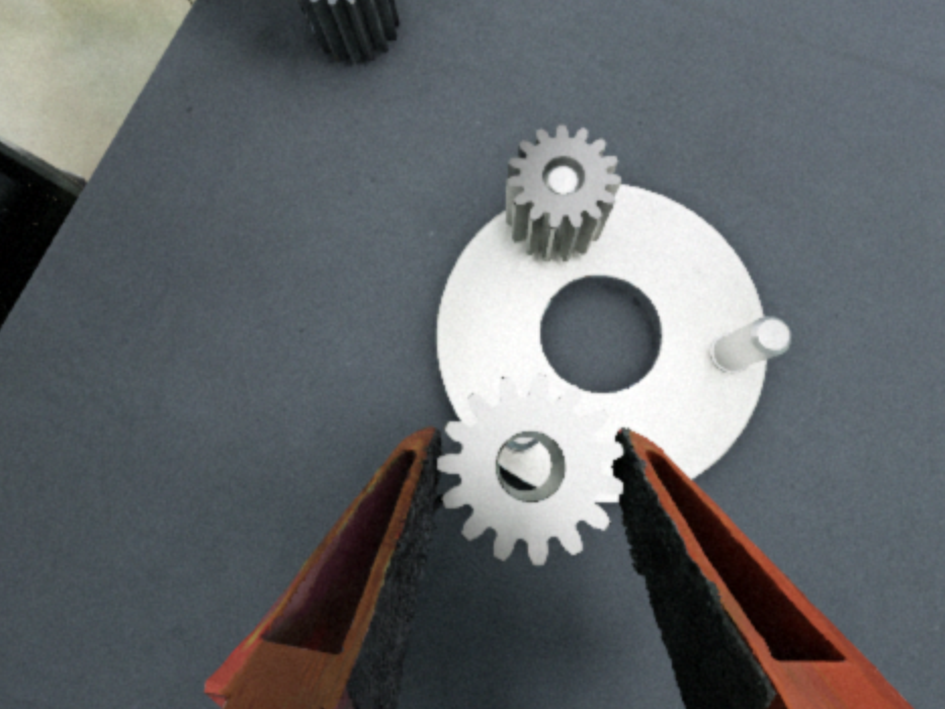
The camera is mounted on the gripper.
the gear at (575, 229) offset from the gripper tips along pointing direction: 7 centimeters
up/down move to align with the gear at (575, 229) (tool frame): Up by 5 centimeters
